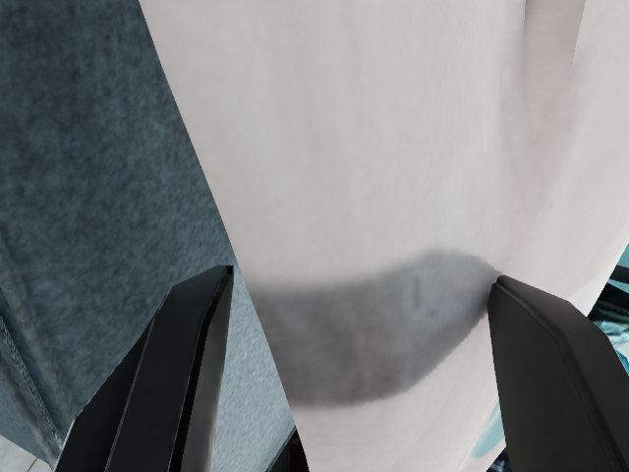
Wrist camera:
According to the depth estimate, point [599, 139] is 0.121 metres from the camera.
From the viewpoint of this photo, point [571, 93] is 0.102 metres away.
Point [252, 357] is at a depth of 0.341 metres.
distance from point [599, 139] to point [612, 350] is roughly 0.052 metres
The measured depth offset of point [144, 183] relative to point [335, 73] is 0.152 metres.
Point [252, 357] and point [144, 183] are 0.155 metres apart.
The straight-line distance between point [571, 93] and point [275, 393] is 0.323 metres.
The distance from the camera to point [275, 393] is 0.393 metres.
